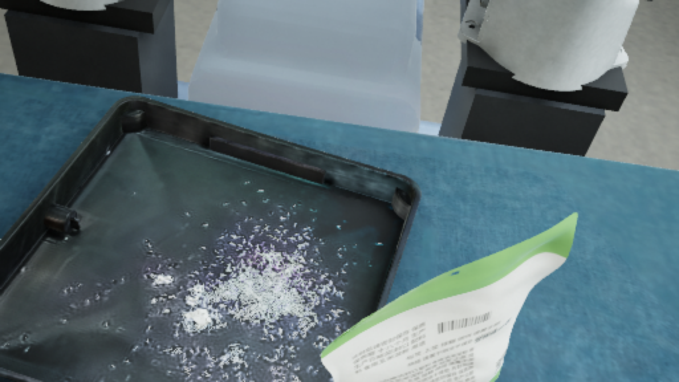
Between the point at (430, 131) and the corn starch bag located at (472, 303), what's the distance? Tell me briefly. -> Approximately 101.2 centimetres.
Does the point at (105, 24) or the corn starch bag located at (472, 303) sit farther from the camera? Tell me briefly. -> The point at (105, 24), by depth.
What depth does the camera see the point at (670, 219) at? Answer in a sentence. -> It's roughly 68.3 centimetres from the lens.
